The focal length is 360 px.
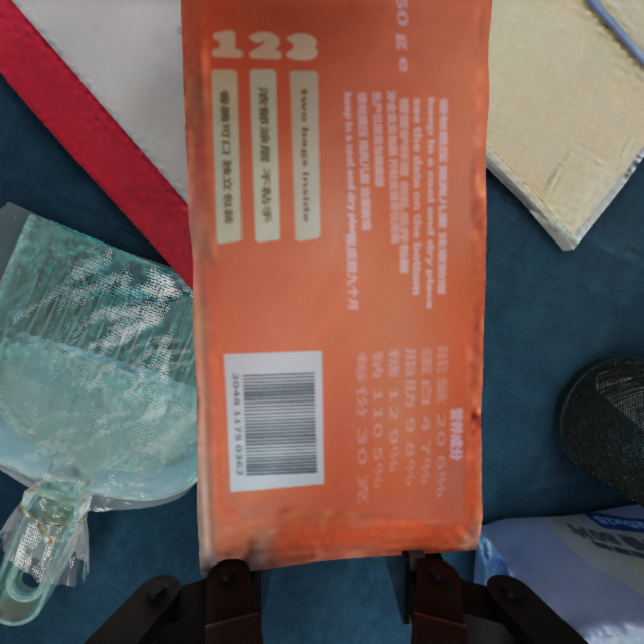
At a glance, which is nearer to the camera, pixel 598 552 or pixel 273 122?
pixel 273 122

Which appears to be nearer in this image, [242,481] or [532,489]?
[242,481]

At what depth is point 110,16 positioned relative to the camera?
0.606 feet

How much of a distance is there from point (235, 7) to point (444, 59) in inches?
2.32

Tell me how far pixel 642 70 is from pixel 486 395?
0.719 feet

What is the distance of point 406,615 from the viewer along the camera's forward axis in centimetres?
11.3

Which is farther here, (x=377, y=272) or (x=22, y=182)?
(x=22, y=182)

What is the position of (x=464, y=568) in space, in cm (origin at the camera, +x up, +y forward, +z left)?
(-17.6, 25.5, -10.2)

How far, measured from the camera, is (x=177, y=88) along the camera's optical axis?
19.1 cm

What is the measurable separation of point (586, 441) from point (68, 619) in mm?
353

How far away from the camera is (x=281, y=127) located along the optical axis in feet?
0.327

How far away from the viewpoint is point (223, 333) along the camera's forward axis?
10.4 cm

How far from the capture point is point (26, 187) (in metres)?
0.205

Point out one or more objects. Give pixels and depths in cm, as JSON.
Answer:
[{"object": "blue clothes hanger", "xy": [639, 54], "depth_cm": 21.0}, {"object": "orange box", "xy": [331, 461], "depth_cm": 11.0}]

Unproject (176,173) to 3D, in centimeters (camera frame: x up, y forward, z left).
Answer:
(8.1, 19.5, 7.9)

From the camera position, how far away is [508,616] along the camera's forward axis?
0.091m

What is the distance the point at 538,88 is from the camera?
0.210 meters

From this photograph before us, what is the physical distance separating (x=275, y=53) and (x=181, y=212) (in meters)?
0.122
